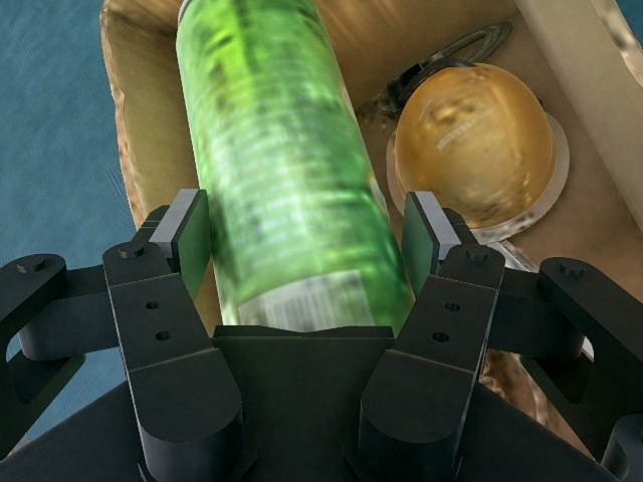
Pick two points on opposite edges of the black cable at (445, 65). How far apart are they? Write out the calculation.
Physical size ≈ 7.8 cm
Edges: (378, 108), (512, 24)
Size in pixels = √((512 − 378)² + (108 − 24)²) = 158 px
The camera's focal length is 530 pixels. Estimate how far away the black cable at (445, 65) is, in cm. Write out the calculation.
Distance from the camera = focal length × physical size / size in pixels = 530 × 7.8 / 158 = 26.2 cm
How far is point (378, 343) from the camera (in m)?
0.088
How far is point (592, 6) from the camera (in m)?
0.114
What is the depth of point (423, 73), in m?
0.251
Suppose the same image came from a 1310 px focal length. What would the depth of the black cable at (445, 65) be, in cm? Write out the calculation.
Distance from the camera = focal length × physical size / size in pixels = 1310 × 7.8 / 158 = 64.7 cm
